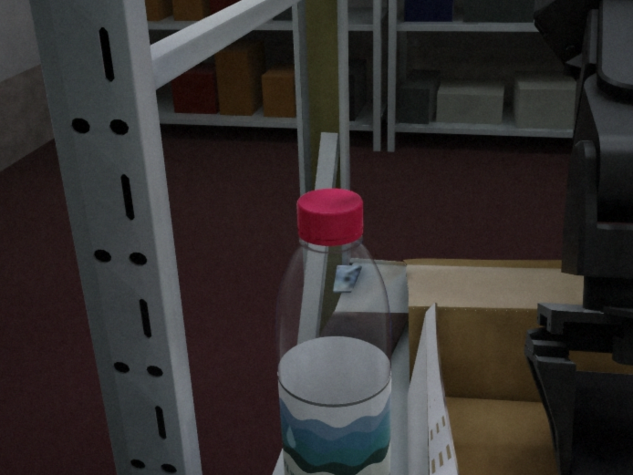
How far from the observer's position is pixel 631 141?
43.2cm

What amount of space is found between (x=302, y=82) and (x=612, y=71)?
322mm

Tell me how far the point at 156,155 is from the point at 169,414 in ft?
0.460

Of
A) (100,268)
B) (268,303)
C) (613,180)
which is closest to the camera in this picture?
(100,268)

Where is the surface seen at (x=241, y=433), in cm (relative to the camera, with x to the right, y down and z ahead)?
(-16.5, 42.9, 166.7)

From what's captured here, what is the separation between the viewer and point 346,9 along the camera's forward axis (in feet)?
2.228

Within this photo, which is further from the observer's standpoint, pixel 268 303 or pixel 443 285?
pixel 268 303

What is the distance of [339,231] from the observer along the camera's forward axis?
0.363 metres

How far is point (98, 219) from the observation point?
13.95 inches

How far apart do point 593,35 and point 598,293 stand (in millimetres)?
208

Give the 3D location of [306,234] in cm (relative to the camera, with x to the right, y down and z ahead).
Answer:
(-0.5, -0.1, 36.9)

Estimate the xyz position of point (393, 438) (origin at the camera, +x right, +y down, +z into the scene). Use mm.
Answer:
(55, 144, 550)

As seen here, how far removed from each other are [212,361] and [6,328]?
2.027 feet

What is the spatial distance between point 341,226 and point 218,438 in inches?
54.53

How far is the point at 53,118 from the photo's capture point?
33.6 centimetres

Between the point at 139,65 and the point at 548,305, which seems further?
the point at 548,305

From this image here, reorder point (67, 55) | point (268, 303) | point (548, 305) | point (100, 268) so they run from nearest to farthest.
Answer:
point (67, 55)
point (100, 268)
point (548, 305)
point (268, 303)

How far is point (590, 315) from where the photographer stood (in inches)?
16.74

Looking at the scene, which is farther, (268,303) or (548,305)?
(268,303)

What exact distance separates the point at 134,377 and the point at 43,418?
4.862 ft

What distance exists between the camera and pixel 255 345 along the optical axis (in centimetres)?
196.9

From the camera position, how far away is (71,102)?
0.331 meters

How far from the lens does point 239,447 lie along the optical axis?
162.8 centimetres
